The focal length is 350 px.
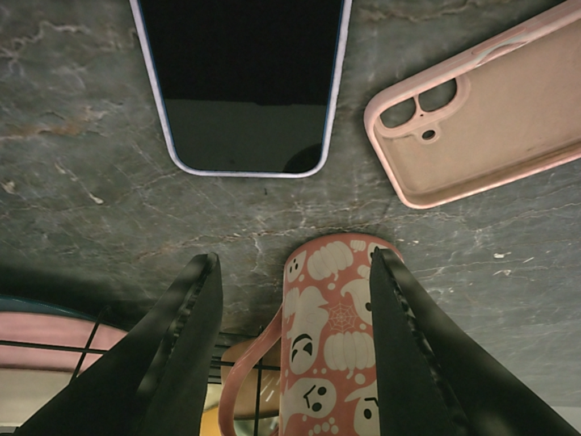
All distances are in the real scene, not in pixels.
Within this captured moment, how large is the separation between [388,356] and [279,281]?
0.194 metres

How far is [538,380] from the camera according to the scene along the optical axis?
435 mm

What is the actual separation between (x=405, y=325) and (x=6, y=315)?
0.268m

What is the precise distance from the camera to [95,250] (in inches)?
9.59

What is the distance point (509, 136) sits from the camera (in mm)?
168

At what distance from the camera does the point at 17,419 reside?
23.9 cm

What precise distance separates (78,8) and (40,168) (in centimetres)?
9.5

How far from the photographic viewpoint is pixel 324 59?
13.4 centimetres

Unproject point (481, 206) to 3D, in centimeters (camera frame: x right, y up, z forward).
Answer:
(11.5, 0.7, 20.9)

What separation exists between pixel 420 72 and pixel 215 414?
363mm

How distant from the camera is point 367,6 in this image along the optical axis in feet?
0.430

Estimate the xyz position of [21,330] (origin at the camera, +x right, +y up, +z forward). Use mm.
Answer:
(-179, -75, 232)

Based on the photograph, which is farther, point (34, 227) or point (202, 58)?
point (34, 227)

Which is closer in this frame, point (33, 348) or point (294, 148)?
point (294, 148)

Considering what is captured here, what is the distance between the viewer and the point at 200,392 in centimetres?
8.3

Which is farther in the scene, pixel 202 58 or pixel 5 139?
pixel 5 139

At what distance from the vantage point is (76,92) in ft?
0.515
